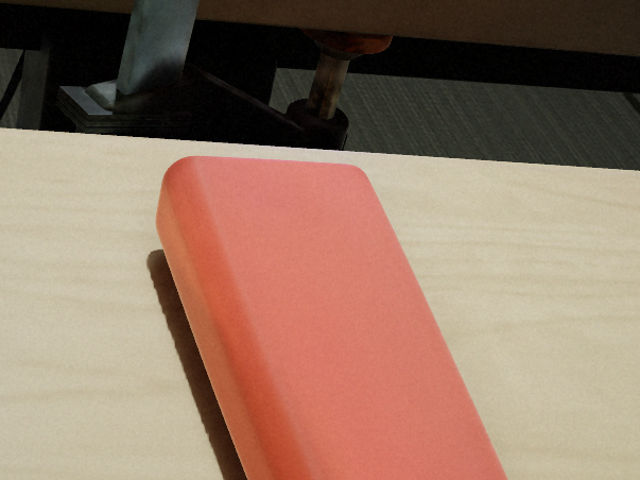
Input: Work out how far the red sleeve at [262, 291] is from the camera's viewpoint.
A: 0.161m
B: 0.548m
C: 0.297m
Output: C
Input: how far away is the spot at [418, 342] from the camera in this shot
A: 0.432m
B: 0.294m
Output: B
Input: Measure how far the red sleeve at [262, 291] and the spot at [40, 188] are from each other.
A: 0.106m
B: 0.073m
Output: B
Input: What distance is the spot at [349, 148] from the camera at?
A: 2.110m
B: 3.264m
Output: A
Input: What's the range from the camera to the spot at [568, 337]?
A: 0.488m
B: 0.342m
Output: B
